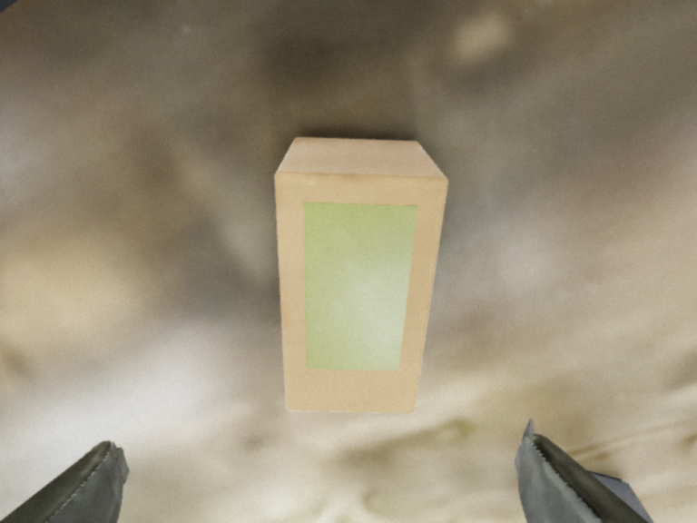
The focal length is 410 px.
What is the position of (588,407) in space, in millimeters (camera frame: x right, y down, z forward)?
(163, 99, 280)

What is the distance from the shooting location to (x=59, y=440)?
0.967 ft

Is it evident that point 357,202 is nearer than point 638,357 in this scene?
Yes

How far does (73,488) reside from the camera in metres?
0.08

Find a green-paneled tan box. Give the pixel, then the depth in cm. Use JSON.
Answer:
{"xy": [344, 318], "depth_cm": 16.6}

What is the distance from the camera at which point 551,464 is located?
0.277ft

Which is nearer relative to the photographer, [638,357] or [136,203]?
[136,203]

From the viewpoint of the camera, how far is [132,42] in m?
0.18

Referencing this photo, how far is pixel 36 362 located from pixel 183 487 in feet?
0.47

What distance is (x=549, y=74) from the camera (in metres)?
0.19

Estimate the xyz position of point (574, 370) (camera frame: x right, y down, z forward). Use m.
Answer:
(0.145, 0.070, 0.265)

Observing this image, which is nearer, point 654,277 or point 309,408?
point 309,408

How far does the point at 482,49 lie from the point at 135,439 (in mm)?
325

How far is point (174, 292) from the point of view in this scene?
238 millimetres

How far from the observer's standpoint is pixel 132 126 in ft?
0.64

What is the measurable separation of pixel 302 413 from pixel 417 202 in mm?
195

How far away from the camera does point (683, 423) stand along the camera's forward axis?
28.7cm

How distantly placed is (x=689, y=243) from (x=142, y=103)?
11.45 inches
